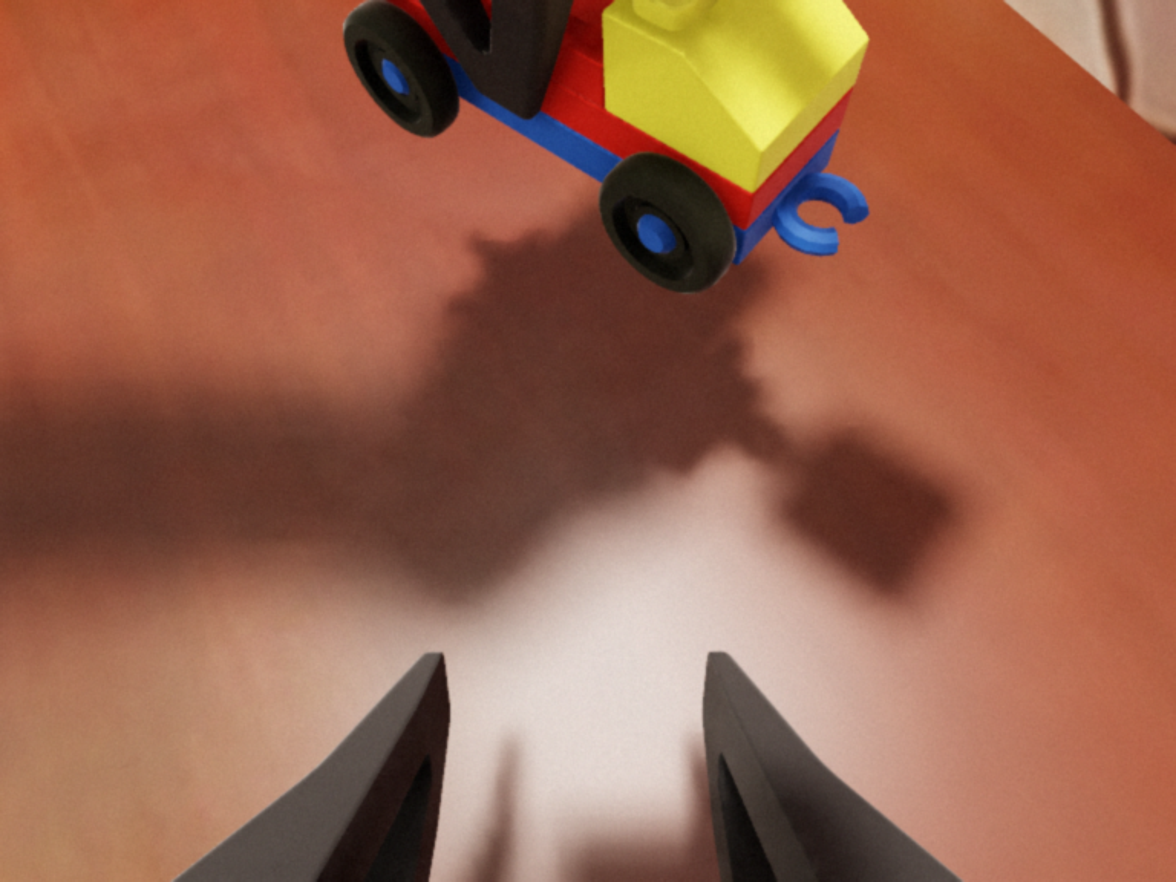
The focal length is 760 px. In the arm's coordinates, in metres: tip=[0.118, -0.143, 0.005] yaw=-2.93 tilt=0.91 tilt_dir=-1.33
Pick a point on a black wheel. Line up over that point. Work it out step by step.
Black wheel: pixel (692, 196)
Where the gripper would land: (593, 713)
Offset right in the image ≈ 0.021 m
Offset up in the image ≈ 0.075 m
Image right, in the arm's axes = (cos(yaw), sin(yaw)) = (cos(-2.93), sin(-2.93)) = (-0.978, -0.210)
Image up, in the arm's axes = (-sin(yaw), cos(yaw)) = (0.210, -0.978)
Move = offset right × image right + offset up × image up = 0.021 × (-0.978, -0.210) + 0.075 × (0.210, -0.978) = (-0.005, -0.078) m
Target = tip + move = (0.118, -0.143) + (-0.005, -0.078) = (0.113, -0.221) m
Length of the move = √((-0.005)² + (-0.078)²) = 0.078 m
Lined up to begin with (within 0.02 m)? 0.078 ≥ 0.02, so no
